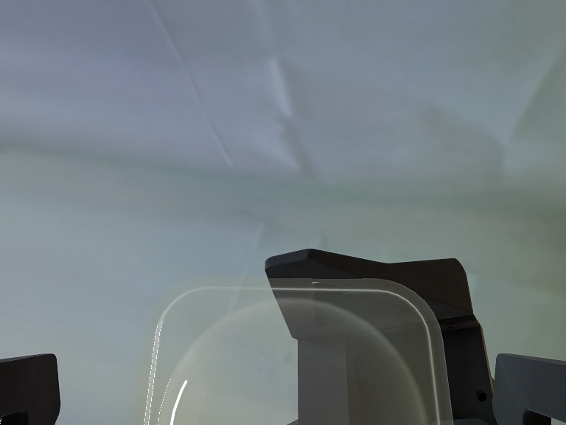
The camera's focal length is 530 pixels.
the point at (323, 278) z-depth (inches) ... 5.7
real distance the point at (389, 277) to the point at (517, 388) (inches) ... 2.0
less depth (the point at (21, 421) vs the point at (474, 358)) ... point at (21, 421)
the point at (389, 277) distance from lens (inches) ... 6.0
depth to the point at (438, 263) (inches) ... 6.9
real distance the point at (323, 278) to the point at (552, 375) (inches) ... 2.5
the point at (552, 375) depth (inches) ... 3.7
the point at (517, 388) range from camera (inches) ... 4.3
